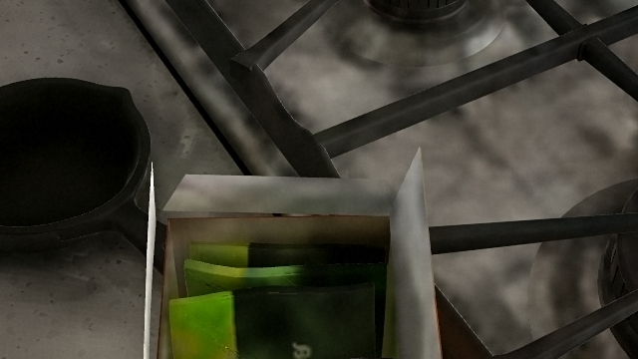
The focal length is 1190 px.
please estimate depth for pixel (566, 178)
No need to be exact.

Maybe 58 cm.

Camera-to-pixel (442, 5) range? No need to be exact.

I'd estimate 64 cm.

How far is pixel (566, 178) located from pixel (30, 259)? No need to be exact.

They're about 26 cm apart.

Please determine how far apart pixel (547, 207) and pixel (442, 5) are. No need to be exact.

roughly 13 cm

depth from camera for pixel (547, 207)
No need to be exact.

It's roughly 57 cm from the lens.

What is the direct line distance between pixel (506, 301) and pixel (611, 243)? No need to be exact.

~5 cm

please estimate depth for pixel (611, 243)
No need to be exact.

It's 52 cm away.

